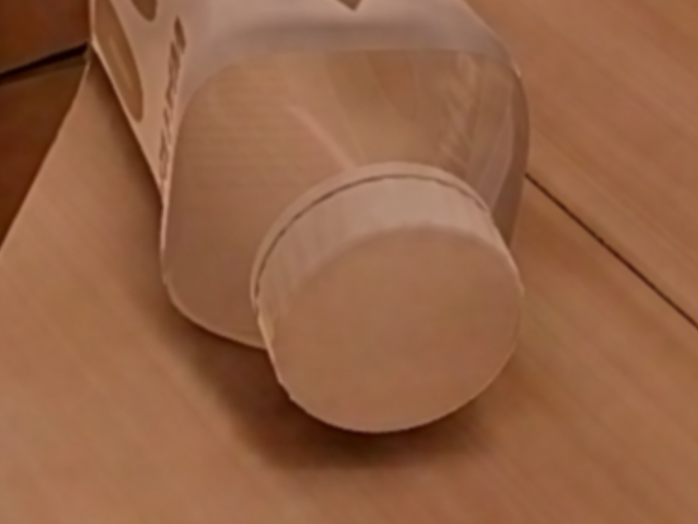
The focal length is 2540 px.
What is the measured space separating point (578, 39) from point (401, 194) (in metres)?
0.168

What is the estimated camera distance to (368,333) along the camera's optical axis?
0.379 m

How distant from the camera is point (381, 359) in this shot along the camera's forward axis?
0.383 m

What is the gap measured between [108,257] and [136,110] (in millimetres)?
30

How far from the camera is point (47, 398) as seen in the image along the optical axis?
1.321 feet

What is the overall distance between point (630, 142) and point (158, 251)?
10.7 cm

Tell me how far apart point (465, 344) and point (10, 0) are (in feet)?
0.464

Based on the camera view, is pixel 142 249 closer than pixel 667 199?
Yes

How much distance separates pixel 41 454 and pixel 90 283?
1.97 inches

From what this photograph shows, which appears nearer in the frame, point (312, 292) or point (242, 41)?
point (312, 292)

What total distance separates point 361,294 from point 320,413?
0.073 ft

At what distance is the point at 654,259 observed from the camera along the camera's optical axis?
46.3 cm

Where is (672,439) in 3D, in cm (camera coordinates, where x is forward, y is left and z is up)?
(41.5, -5.3, -2.9)

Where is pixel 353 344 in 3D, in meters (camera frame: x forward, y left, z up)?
(0.380, -0.001, -0.012)

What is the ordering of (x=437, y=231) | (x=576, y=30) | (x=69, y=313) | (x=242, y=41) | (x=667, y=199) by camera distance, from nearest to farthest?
1. (x=437, y=231)
2. (x=242, y=41)
3. (x=69, y=313)
4. (x=667, y=199)
5. (x=576, y=30)

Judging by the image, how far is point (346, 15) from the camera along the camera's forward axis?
40.5 cm

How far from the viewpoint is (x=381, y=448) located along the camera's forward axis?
403 mm

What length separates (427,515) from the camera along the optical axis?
0.390 meters

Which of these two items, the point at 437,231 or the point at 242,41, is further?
the point at 242,41

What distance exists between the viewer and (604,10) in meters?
0.551

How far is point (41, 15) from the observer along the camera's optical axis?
0.865ft

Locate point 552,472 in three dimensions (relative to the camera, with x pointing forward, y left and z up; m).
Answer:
(0.403, -0.032, -0.033)

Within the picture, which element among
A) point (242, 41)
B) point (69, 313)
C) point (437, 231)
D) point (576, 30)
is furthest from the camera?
point (576, 30)
